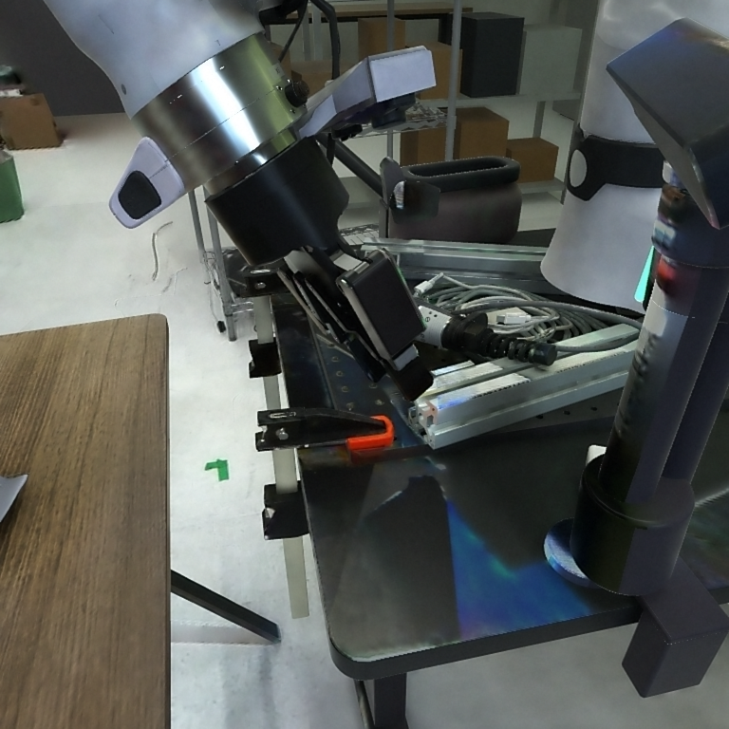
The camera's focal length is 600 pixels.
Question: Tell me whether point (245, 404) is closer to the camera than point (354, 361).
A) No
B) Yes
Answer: A)

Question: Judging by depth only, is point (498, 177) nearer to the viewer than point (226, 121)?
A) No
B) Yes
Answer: A)

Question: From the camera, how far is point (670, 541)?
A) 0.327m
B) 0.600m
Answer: A)

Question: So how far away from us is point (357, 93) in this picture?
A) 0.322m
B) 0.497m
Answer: A)

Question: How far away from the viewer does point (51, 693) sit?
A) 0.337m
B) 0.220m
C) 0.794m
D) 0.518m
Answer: A)

